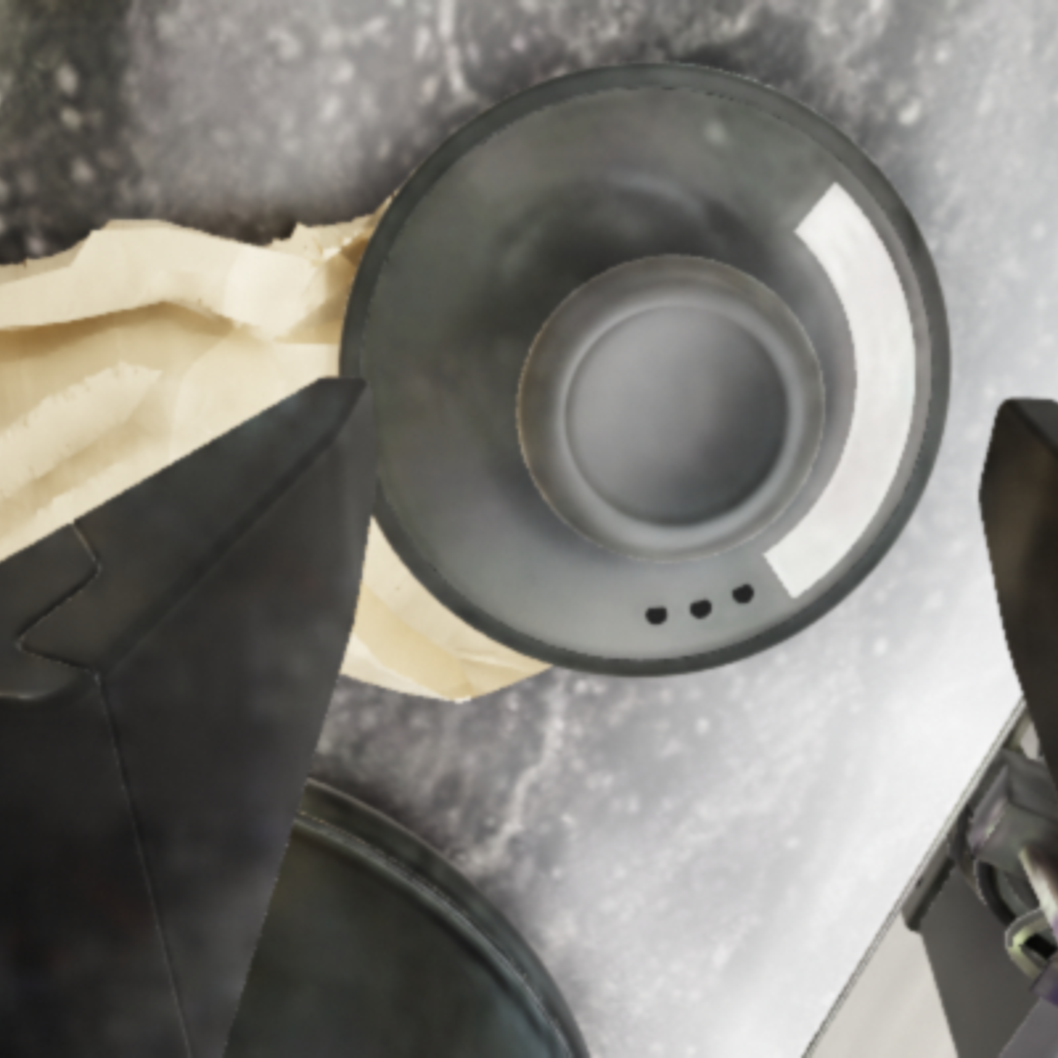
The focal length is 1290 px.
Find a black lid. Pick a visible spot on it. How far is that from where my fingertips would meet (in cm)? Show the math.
Where the fingertips would meet: at (677, 444), depth ~ 11.2 cm
Black lid: at (712, 384), depth ~ 13.9 cm
Ahead = object depth - fingertip depth = 13.9 - 11.2 = 2.7 cm
Right of the fingertips ~ 0.6 cm
Down from the fingertips ~ -0.8 cm
Total distance = sqrt(ahead**2 + right**2 + down**2) = sqrt(2.7**2 + 0.6**2 + (-0.8)**2) = 2.9 cm
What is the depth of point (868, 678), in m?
0.200
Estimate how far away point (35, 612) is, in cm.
6.8
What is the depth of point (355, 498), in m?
0.104
